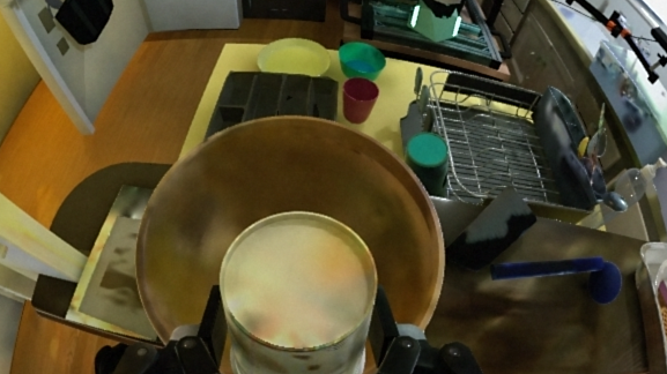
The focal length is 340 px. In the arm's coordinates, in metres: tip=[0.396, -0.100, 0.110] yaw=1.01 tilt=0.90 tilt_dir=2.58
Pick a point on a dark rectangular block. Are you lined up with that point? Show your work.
Dark rectangular block: pixel (479, 254)
Spot straight below the gripper: (294, 334)
Offset right in the image ≈ 0.232 m
Offset up in the image ≈ 0.086 m
Image right, in the arm's axes = (cos(yaw), sin(yaw)) = (cos(1.01), sin(1.01)) = (0.532, 0.847)
Image up, in the arm's axes = (-sin(yaw), cos(yaw)) = (-0.847, 0.532)
Move = offset right × image right + offset up × image up = 0.232 × (0.532, 0.847) + 0.086 × (-0.847, 0.532) = (0.051, 0.242) m
Goal = tip + move = (0.396, -0.100) + (0.051, 0.242) = (0.447, 0.142) m
Distance to move = √(0.051² + 0.242²) = 0.247 m
Lined up (within 0.02 m)? 0.247 ≥ 0.02, so no
